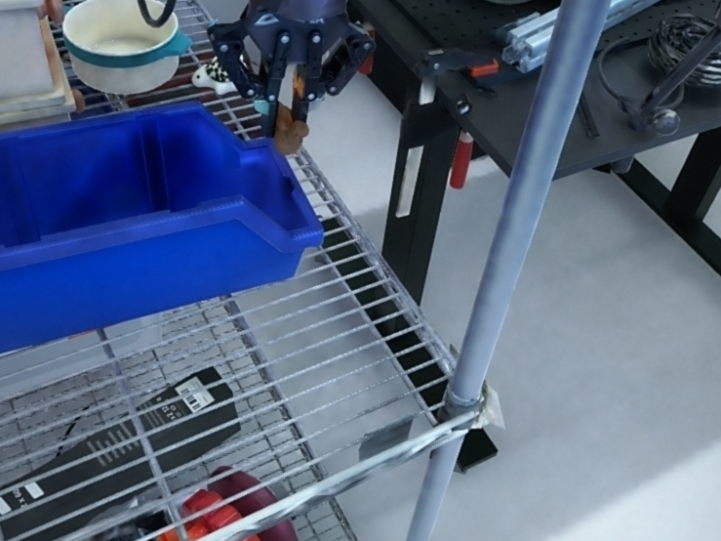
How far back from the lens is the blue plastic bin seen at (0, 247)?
0.6 metres.
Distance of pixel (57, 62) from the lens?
0.8 metres.
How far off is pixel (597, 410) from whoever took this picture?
1.6 metres.
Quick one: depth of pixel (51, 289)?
0.7 metres.
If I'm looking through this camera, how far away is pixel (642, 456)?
1.5 metres.
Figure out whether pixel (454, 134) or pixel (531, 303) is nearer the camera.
Pixel (454, 134).
